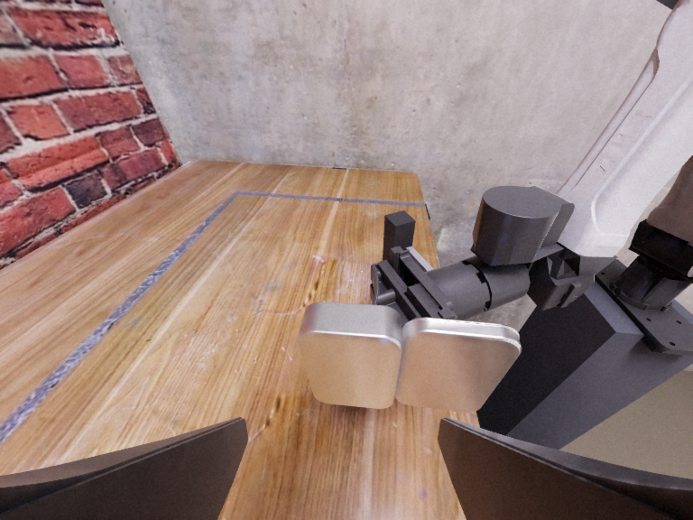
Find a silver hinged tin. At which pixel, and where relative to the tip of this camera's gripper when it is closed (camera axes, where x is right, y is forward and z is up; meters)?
(341,355), offset (-0.001, 0.044, 0.012)

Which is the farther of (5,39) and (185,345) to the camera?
(5,39)

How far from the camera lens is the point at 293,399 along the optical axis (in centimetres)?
28.9

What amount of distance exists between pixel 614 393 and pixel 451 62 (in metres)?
0.78

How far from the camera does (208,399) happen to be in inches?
11.31

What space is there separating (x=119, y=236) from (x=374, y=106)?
68.7 centimetres

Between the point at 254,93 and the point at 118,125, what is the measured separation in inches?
13.73

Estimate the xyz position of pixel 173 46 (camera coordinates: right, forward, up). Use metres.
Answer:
(-0.460, 0.704, 0.568)

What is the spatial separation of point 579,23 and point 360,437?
936 millimetres

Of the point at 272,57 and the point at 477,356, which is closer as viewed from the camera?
the point at 477,356

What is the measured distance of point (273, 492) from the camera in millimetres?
228

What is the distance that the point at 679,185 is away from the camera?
294 mm

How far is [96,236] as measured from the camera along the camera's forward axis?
52.3cm

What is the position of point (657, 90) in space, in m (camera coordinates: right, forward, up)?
(0.227, 0.194, 0.124)

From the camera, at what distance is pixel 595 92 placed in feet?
2.19

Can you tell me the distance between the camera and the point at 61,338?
13.47 inches

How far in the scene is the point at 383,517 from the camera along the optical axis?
0.713 feet

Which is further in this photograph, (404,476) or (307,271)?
(307,271)
